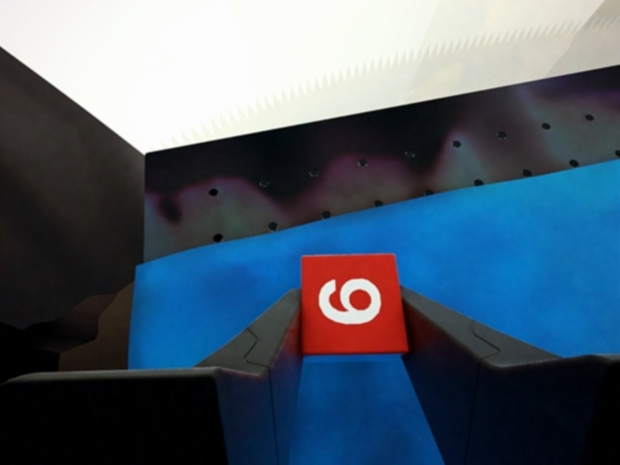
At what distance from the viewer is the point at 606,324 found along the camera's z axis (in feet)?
0.463

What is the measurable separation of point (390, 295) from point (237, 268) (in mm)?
88

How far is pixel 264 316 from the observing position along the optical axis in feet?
0.270

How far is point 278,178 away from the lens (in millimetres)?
184

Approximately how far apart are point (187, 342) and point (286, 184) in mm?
97

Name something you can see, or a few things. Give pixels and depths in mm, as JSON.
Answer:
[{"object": "red cube", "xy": [358, 304], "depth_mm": 92}]

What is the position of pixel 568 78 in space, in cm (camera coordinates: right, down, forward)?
(17.8, -10.6, 21.5)

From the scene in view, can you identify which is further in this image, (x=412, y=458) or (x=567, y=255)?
(x=567, y=255)

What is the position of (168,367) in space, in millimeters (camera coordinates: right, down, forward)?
(-63, 60, 137)

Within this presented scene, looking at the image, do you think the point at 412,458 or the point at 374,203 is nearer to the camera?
the point at 412,458

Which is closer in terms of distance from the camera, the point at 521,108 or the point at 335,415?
the point at 335,415

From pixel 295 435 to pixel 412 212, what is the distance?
0.391 ft

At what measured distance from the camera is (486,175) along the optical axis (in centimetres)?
18.1

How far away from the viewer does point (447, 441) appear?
7.2 cm

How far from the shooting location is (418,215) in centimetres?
16.8

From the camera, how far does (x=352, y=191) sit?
178 mm

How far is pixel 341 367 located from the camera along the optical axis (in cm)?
13.6

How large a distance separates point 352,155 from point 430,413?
14.5 centimetres
